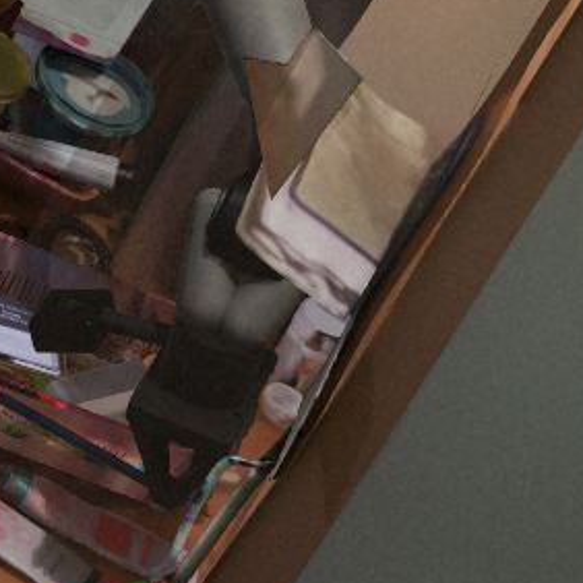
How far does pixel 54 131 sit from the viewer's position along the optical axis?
3268mm

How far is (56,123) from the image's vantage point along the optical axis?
326.3 cm

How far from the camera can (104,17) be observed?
10.781ft

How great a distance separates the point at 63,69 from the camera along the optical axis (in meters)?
3.27

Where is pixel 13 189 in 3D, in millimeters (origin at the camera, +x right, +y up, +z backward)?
(-187, 69, -3228)

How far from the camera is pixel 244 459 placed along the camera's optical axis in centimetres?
267.7

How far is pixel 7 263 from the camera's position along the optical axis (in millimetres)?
3084

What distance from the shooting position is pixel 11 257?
10.114ft

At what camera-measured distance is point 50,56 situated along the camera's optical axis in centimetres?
328.0

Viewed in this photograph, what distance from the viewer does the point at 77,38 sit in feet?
10.65
